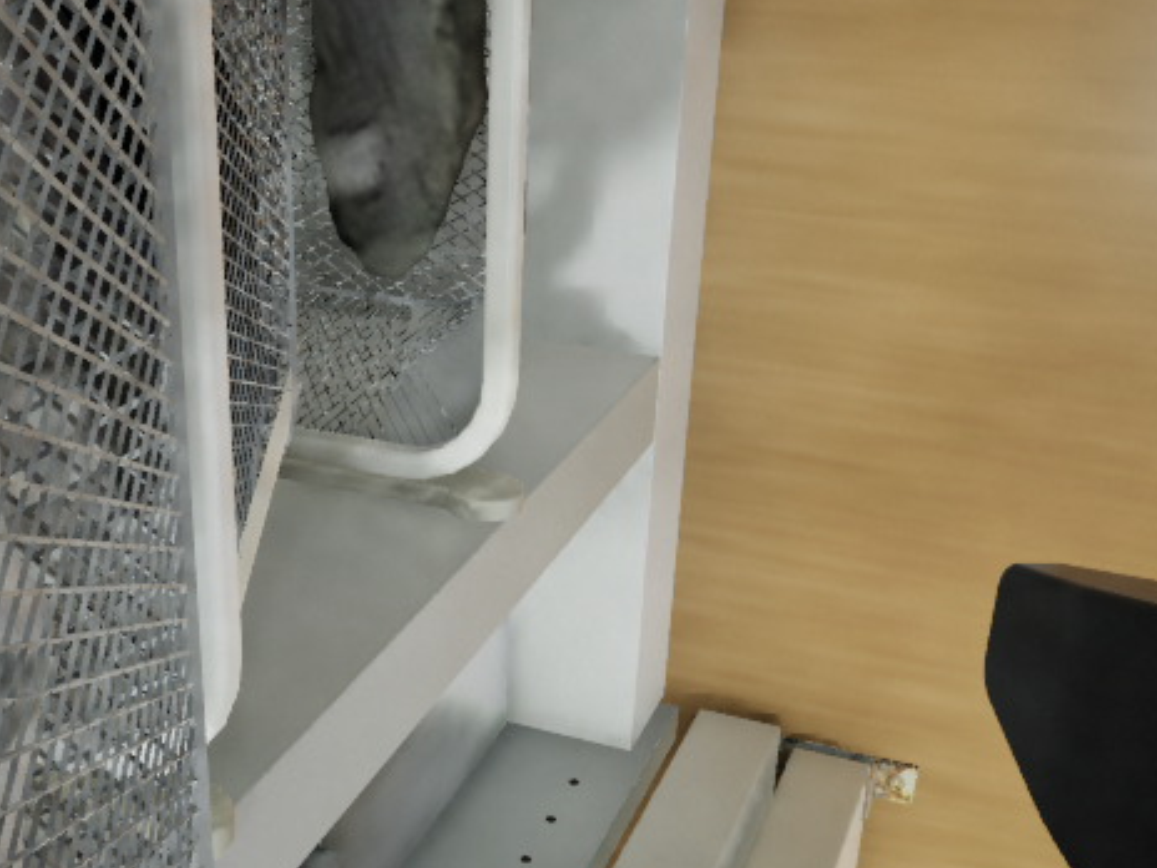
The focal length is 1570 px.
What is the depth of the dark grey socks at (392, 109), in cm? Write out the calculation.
Actual size ≈ 6.5 cm
Opposite edges: (309, 107), (485, 112)
Apparent size = √((485 - 309)² + (112 - 107)²) = 176 px
Depth = focal length × actual size / apparent size = 1570 × 6.5 / 176 = 58.0 cm
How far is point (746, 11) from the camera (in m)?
0.649
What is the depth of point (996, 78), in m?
0.620
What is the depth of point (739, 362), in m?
0.710
